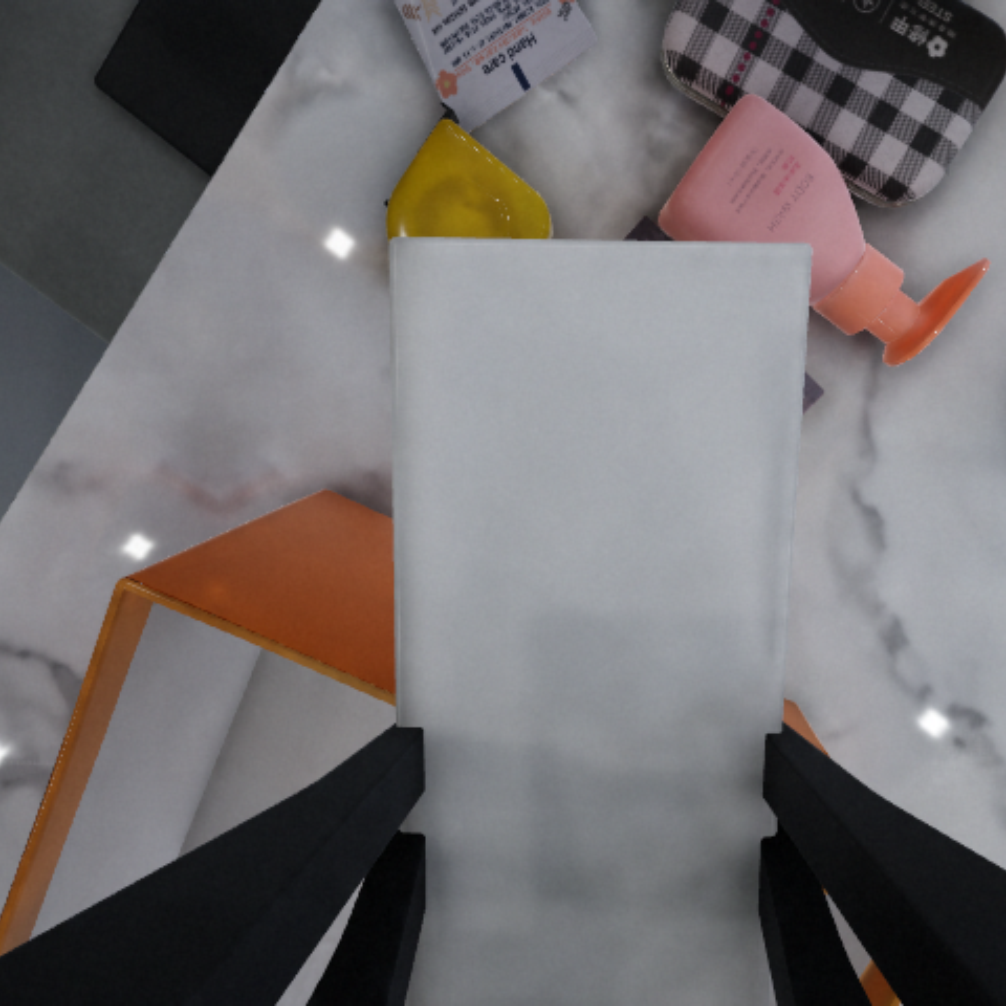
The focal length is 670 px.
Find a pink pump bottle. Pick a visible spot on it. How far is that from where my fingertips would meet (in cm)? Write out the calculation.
Where the fingertips would meet: at (593, 732), depth: about 11.3 cm
Pink pump bottle: at (761, 151), depth: about 19.4 cm
Ahead = object depth - fingertip depth = 19.4 - 11.3 = 8.1 cm
Right of the fingertips: about 5.0 cm
Down from the fingertips: about -13.9 cm
Distance = sqrt(ahead^2 + right^2 + down^2) = sqrt(8.1^2 + 5.0^2 + (-13.9)^2) = 16.8 cm
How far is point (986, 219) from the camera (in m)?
0.233
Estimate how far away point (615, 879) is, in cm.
9.8
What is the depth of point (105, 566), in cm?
26.4
